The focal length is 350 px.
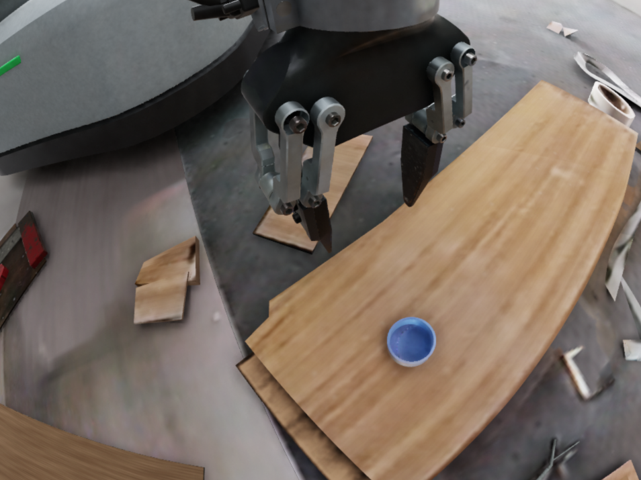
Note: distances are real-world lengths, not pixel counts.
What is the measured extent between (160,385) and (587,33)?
0.928 meters

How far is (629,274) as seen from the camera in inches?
9.25

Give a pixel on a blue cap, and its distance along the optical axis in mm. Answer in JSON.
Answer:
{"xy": [409, 340], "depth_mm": 215}

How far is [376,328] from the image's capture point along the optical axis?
224mm

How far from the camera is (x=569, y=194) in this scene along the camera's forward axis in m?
0.255

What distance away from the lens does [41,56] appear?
25.0 centimetres

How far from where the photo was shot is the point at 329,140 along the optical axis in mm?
117

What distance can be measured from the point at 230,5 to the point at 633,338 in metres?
0.369

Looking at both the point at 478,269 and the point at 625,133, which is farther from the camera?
the point at 625,133

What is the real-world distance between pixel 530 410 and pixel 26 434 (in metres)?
0.465

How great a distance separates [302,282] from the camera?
0.825 ft

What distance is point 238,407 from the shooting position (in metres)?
0.237

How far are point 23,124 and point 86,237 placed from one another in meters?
0.191

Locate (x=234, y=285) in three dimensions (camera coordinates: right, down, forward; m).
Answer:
(-0.076, 0.040, 0.297)

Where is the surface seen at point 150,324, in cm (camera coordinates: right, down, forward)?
(-15.5, 7.7, 28.6)

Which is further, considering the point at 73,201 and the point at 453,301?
the point at 73,201

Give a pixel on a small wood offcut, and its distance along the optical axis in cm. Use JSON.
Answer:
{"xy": [153, 294], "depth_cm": 28.9}

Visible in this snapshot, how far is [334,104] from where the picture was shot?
106 mm

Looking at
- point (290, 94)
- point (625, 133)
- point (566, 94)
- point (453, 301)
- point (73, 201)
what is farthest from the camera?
point (73, 201)
